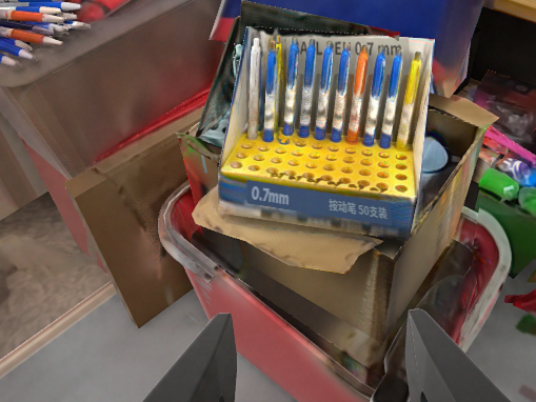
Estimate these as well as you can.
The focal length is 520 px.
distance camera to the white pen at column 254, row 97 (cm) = 48.3
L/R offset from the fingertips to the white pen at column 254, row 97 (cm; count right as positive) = -5.2
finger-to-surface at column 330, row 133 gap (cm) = 42.2
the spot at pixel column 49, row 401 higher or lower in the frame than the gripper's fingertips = lower
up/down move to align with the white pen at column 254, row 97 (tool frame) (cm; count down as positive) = 9.3
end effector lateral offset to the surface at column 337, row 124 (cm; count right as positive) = 2.7
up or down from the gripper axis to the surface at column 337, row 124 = down
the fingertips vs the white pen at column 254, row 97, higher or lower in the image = lower
